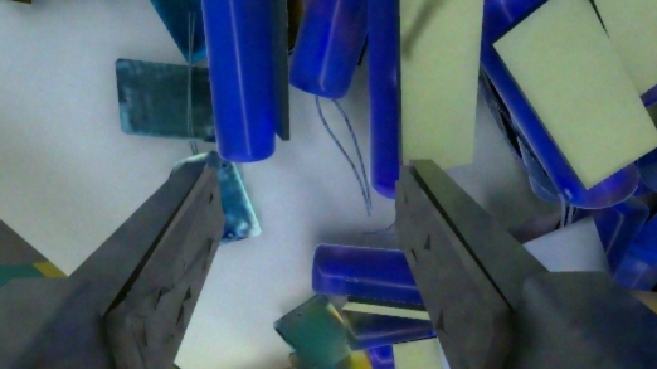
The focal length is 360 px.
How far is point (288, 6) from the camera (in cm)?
10.9
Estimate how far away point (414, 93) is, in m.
0.077
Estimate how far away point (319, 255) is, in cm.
12.9
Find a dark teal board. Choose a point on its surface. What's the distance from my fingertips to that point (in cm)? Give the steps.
Where the fingertips would meet: pixel (308, 198), depth ≈ 7.3 cm
Dark teal board: pixel (141, 82), depth ≈ 11.3 cm
Forward = object depth − fingertip depth = 11.3 − 7.3 = 4.0 cm
Right of the fingertips ≈ -5.3 cm
Down from the fingertips ≈ -3.3 cm
Total distance = √(forward² + right² + down²) = √(4.0² + (-5.3)² + (-3.3)²) = 7.4 cm
